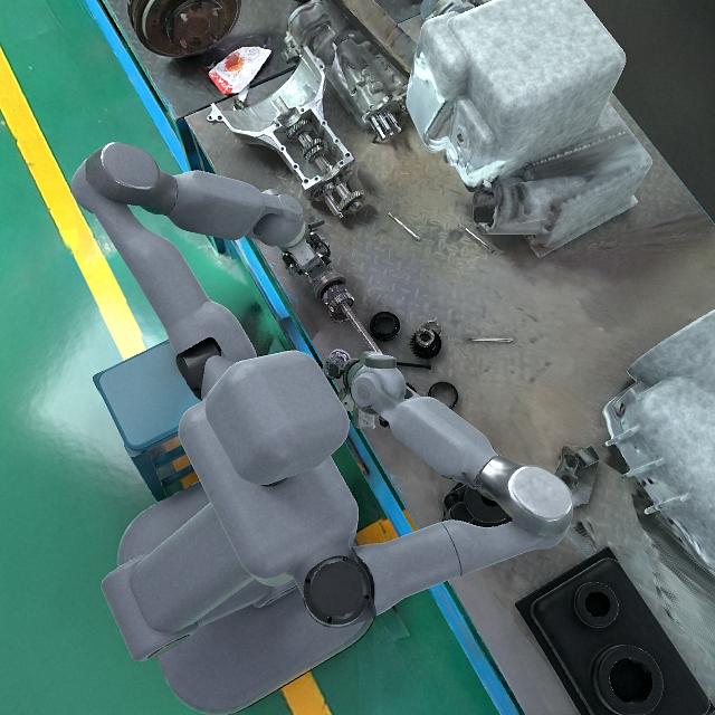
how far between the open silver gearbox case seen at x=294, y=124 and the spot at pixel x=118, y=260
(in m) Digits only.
1.03
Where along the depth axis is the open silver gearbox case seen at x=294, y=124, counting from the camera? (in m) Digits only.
1.94
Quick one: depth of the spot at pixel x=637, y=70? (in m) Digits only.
3.02
